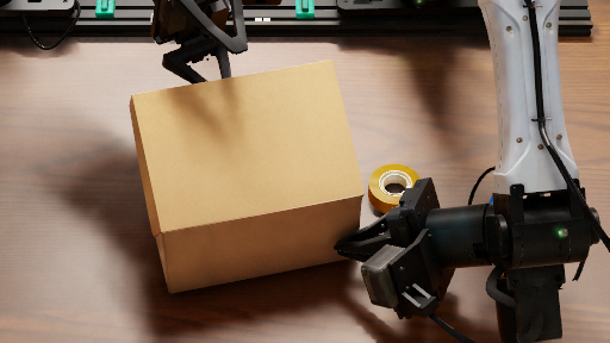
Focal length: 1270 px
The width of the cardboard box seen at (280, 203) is 8 inches.
